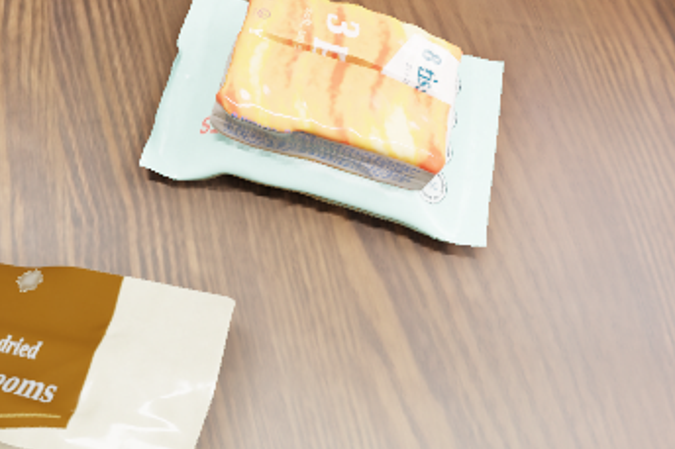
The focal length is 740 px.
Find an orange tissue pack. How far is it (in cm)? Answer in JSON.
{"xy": [322, 49], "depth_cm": 22.6}
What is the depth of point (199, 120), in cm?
24.8
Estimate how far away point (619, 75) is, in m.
0.314
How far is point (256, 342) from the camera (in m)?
0.245
